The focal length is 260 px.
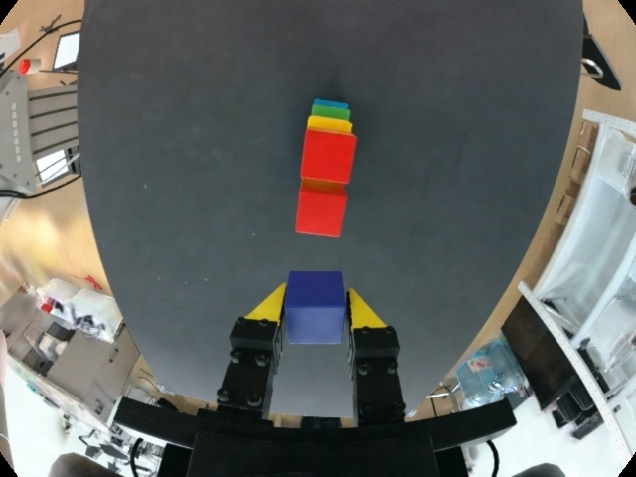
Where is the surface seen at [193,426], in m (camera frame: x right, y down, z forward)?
(-0.039, 0.058, 0.061)

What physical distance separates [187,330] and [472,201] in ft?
1.604

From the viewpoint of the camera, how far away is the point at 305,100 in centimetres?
24.0

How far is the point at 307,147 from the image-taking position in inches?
5.91

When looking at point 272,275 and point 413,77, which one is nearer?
point 413,77

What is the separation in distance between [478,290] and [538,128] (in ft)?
0.853

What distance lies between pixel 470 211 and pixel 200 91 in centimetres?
34.8

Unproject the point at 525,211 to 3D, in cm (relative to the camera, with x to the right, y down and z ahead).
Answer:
(29.6, -3.9, 29.4)

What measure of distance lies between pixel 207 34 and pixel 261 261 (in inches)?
11.05

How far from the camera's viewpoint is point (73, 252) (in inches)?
49.18

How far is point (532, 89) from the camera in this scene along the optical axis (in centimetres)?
21.4

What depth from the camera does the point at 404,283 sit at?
0.352m

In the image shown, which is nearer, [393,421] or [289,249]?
[393,421]

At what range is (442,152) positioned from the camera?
263 millimetres

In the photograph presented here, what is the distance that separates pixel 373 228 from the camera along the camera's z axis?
0.310 m

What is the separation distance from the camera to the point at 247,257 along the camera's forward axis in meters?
0.332

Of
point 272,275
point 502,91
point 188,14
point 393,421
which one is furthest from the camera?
point 272,275

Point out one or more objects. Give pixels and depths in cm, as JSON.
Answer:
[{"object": "blue-violet cube", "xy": [309, 295], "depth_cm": 13.1}, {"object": "red cube", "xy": [330, 146], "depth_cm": 15.0}, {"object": "yellow cube", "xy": [332, 122], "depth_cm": 17.0}]
